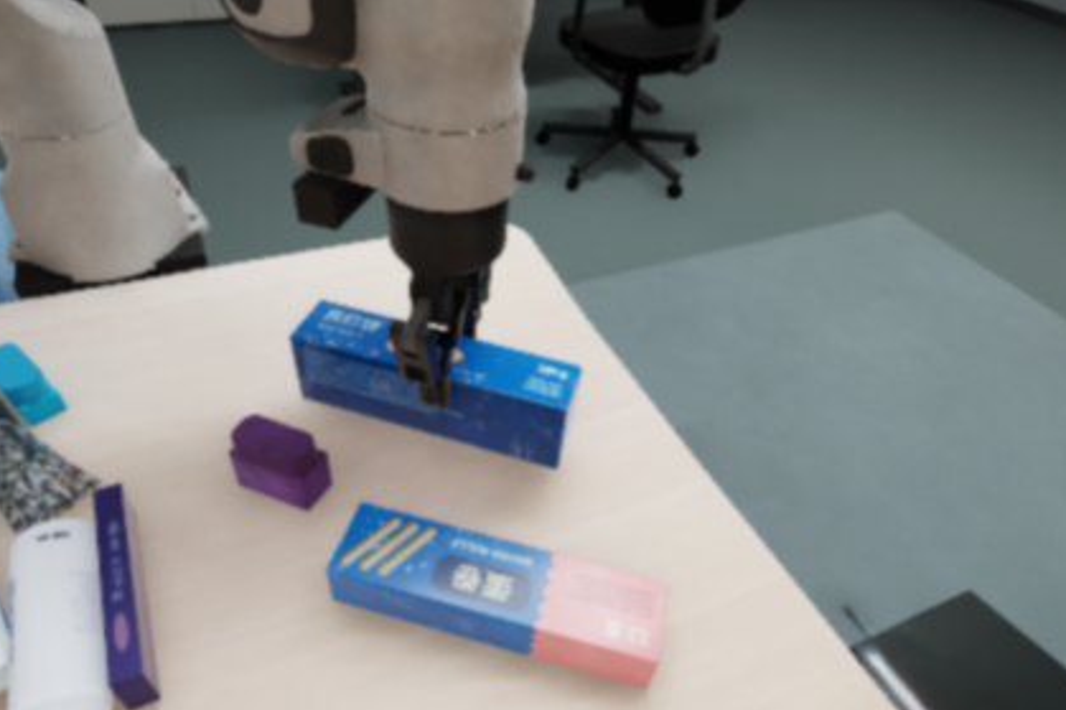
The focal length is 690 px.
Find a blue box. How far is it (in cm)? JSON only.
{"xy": [535, 410], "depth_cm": 48.8}
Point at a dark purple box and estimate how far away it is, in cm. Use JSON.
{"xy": [131, 617], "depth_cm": 40.7}
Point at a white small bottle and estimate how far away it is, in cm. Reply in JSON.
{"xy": [52, 584], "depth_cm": 40.4}
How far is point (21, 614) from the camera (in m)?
0.393
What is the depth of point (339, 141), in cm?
38.2
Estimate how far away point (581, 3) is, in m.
2.106
